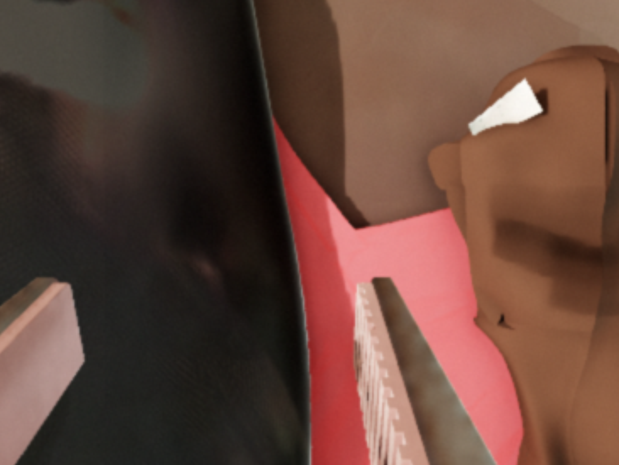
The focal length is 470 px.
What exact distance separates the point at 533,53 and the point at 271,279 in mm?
265

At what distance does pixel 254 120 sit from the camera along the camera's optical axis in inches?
8.92

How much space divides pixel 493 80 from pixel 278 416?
261 mm

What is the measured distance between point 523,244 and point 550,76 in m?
0.09

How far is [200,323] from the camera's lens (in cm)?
21.3

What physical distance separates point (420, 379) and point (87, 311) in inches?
6.67

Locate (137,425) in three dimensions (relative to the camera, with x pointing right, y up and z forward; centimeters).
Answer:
(-7.6, -8.5, 20.9)

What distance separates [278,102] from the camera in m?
0.26

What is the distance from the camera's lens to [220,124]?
216mm

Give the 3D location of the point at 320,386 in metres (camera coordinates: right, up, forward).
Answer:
(0.006, -0.084, 0.262)

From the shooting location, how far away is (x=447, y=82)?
0.31 metres

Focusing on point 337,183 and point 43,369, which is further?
point 337,183

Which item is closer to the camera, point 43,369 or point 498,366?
point 43,369

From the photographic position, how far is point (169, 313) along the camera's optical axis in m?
0.21

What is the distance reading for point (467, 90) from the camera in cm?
31.8

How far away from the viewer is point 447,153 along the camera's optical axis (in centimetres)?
29.1

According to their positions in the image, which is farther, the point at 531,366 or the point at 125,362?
the point at 531,366
